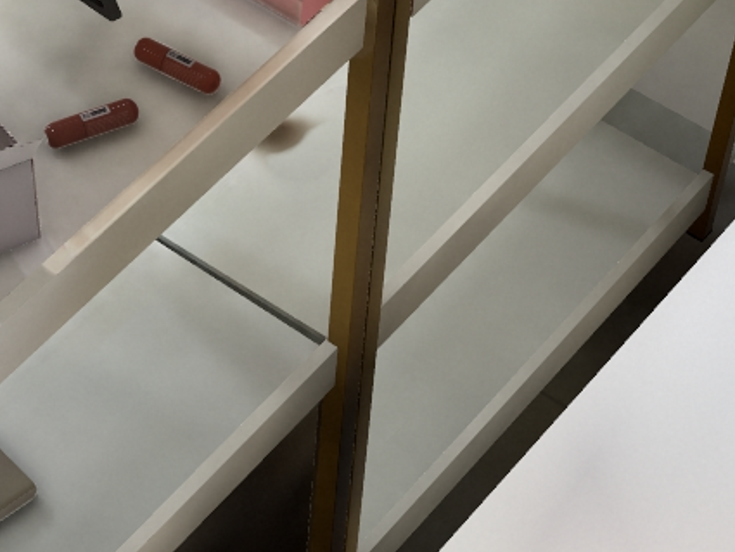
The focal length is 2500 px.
[request] Tell me how far it is between the spot at (621, 56) and the reddish brown lipstick tube near (128, 109). A rough figure will do. Use a full sentence.
[reply] Between the spot at (621, 56) and the reddish brown lipstick tube near (128, 109), the distance is 0.8 meters.
[request] Checking: how far is the spot at (550, 141) from my camera right now? A rough figure will do. Use a full sentence.
[reply] In camera coordinates, the spot at (550, 141) has a depth of 2.6 meters.
[request] i need the depth for the spot at (156, 537)
A rough figure will do. Use a full sentence.
[reply] From the viewpoint of this photo, the spot at (156, 537) is 2.3 meters away.
[request] The spot at (621, 56) closer than the reddish brown lipstick tube near (128, 109)?
[reply] No.
[request] What's the distance from my viewpoint to the red lipstick tube near (146, 47)? A rough figure will do. Use a full sentence.
[reply] The red lipstick tube near (146, 47) sits 2.0 meters from the camera.
[request] The spot at (230, 540) and the spot at (498, 416): which of them is farther from the lens? Use a full sentence.
[reply] Of the spot at (230, 540) and the spot at (498, 416), the one farther from the camera is the spot at (498, 416).
